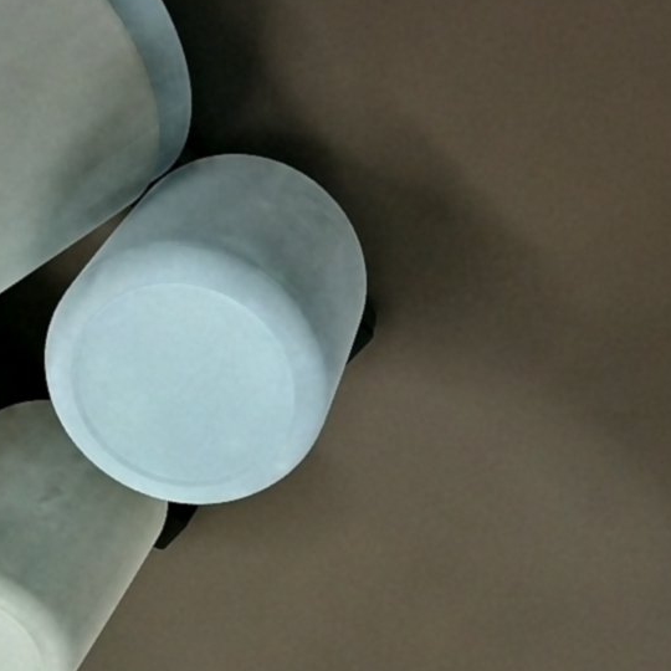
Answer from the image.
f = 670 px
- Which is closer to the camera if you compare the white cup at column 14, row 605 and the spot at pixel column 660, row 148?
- The white cup at column 14, row 605
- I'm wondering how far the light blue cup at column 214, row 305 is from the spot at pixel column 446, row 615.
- 0.233 meters
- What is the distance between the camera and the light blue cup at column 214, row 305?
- 0.127 meters
